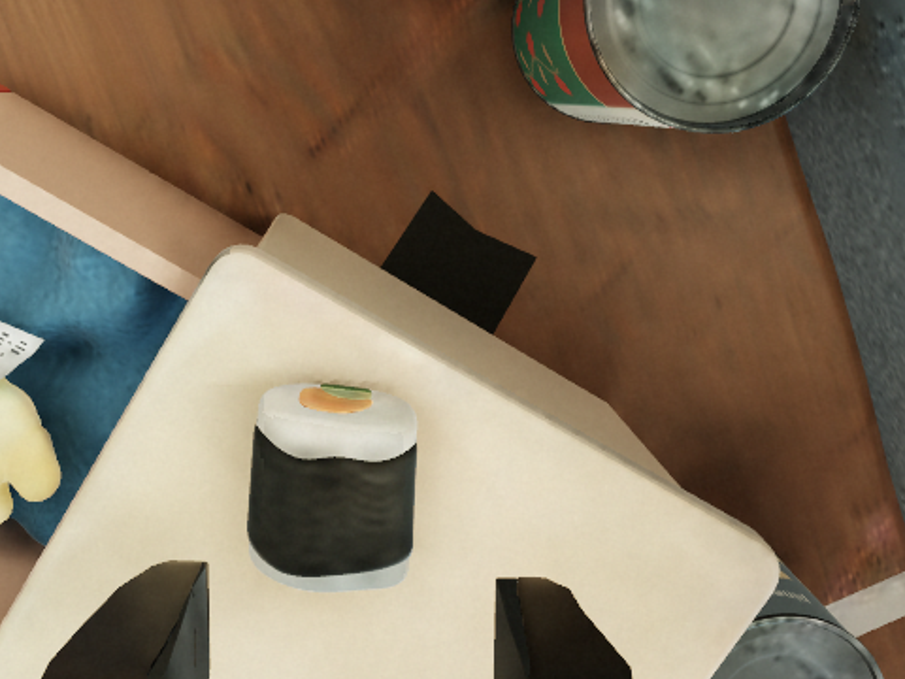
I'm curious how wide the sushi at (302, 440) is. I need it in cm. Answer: 3.2 cm
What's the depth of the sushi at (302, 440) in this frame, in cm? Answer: 15.1 cm
